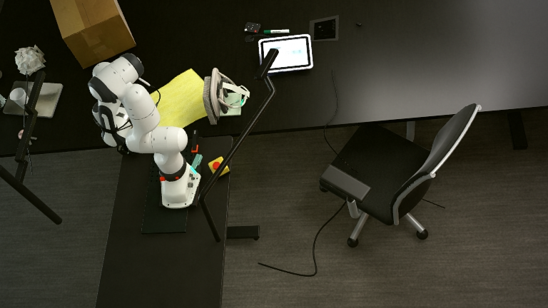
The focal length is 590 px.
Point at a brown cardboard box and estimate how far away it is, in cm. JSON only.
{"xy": [94, 29], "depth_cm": 314.1}
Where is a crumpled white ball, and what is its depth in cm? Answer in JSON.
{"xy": [28, 60], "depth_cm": 330.0}
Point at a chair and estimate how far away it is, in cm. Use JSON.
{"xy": [390, 155], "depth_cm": 316.8}
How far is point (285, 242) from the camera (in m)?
3.41
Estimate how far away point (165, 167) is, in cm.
248.3
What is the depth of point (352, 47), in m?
3.11
